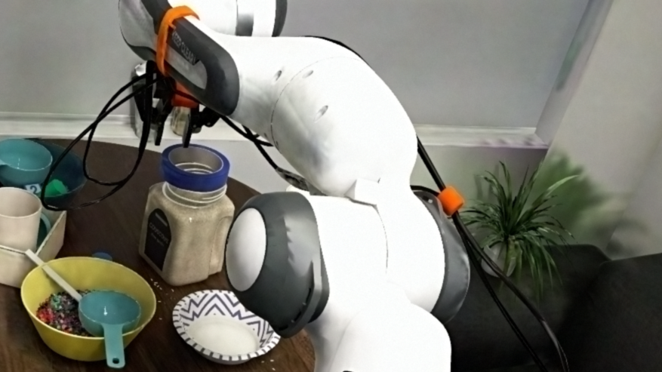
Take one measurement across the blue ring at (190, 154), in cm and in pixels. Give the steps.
True size ≈ 9.7 cm
Edges: (160, 161), (228, 173)
Apparent size = √((228 - 160)² + (173 - 161)²) = 69 px
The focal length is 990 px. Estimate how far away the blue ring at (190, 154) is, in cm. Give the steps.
Distance from the camera = focal length · true size / apparent size = 990 · 9.7 / 69 = 139.2 cm
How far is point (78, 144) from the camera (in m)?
1.742
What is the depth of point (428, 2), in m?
2.269
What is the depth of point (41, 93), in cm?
216.8
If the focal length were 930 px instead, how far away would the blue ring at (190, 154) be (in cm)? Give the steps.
Distance from the camera = focal length · true size / apparent size = 930 · 9.7 / 69 = 130.7 cm
